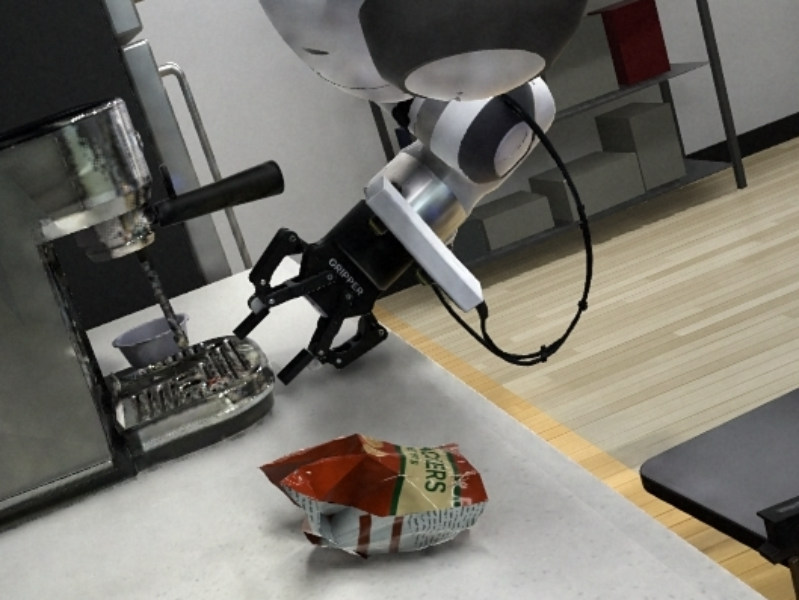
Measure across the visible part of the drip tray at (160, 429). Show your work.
True size ≈ 14.6 cm
Edges: (115, 426), (273, 369)
Size in pixels = √((273 - 115)² + (426 - 369)²) = 168 px
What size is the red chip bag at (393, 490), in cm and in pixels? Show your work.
True size ≈ 10.3 cm
Edges: (303, 508), (480, 473)
Size in pixels = √((480 - 303)² + (508 - 473)²) = 180 px
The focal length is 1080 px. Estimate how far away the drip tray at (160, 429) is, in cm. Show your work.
Distance = focal length · true size / size in pixels = 1080 · 14.6 / 168 = 93.9 cm
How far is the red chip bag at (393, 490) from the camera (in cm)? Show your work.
Distance = focal length · true size / size in pixels = 1080 · 10.3 / 180 = 61.8 cm
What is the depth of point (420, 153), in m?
0.970
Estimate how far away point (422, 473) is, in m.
0.622
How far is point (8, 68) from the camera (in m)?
1.498
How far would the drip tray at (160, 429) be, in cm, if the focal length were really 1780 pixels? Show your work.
Distance = focal length · true size / size in pixels = 1780 · 14.6 / 168 = 154.7 cm
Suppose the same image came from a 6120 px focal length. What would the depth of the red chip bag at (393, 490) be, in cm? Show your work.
Distance = focal length · true size / size in pixels = 6120 · 10.3 / 180 = 350.2 cm
